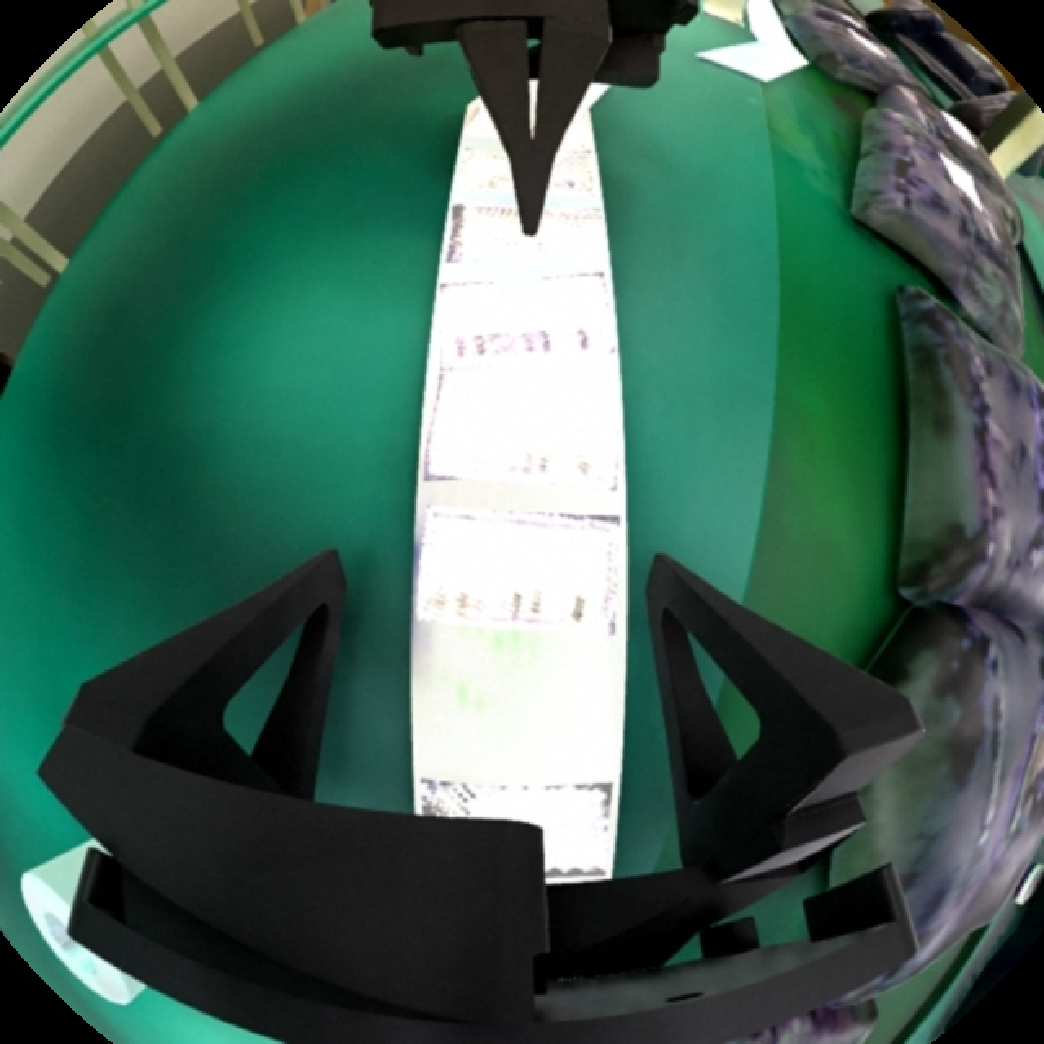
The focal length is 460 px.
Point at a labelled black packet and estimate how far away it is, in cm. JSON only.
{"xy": [937, 212], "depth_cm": 14.5}
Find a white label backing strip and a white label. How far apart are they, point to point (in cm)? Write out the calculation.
White label backing strip: pixel (571, 723), depth: about 12.3 cm
White label: pixel (477, 579), depth: about 12.7 cm
Gap in the image plane: about 5.0 cm
Depth gap = 12.7 - 12.3 = 0.4 cm
Total distance = sqrt(gap in the image plane^2 + depth gap^2) = sqrt(5.0^2 + 0.4^2) = 5.0 cm
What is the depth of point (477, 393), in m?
0.14
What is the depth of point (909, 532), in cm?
14.3
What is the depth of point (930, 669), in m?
0.12
